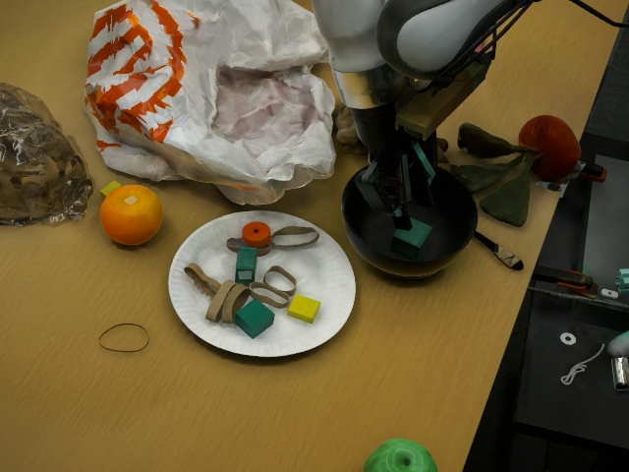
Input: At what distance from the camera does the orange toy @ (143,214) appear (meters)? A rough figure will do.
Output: Around 1.4 m
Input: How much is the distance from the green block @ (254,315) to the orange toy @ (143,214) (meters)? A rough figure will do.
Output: Around 0.2 m
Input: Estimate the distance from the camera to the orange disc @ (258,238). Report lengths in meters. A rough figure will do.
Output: Around 1.4 m
